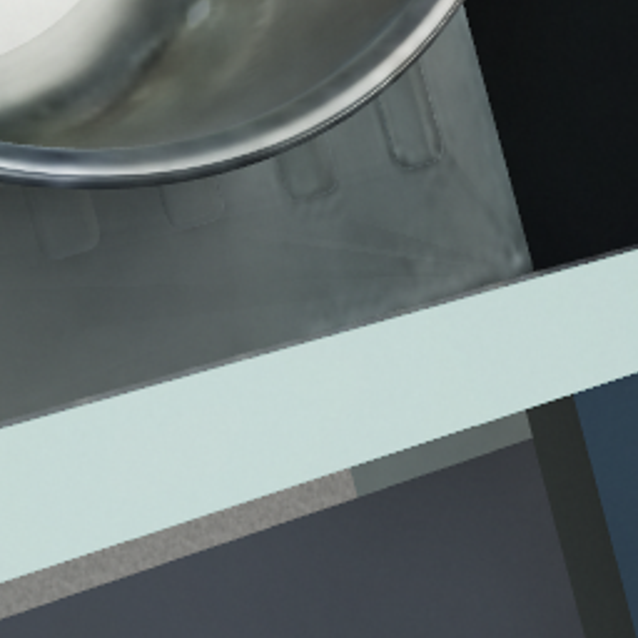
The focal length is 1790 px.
Estimate the real-world distance between the spot at <115, 614> and the spot at <564, 200>. Use millimeters. Just the number. 590
How far back from the lens is the spot at <564, 200>? Use millimeters. Just the number. 241
What depth does the camera see the spot at <599, 210> at? Use millimeters. Just the number. 236
What's the depth to the spot at <3, 130>? Use millimeters. Just the number. 207
What is the distance between the spot at <198, 529> and the spot at <312, 120>, measured point to point? Use millimeters. Just the number. 666
Please tell me the depth of the spot at <312, 120> as seen from the camera. Use millimeters. Just the number. 173
Give me the difference in range between the spot at <198, 529> and the spot at <552, 148>, the first being farther. Use millimeters. Just the number. 585
